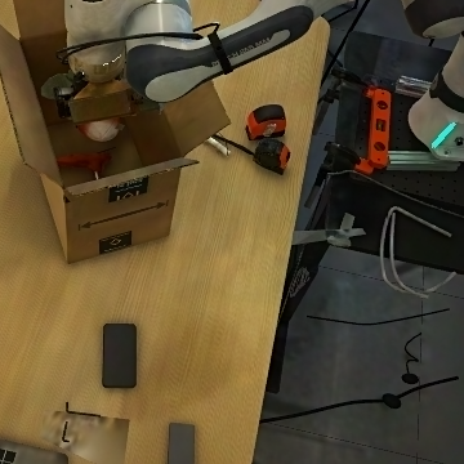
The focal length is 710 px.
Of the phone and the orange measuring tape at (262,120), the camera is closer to the phone.
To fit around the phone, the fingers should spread 0.06 meters.
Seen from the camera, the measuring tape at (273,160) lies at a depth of 1.47 meters.
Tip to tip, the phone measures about 0.12 meters.
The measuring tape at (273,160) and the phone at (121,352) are 0.51 meters apart.
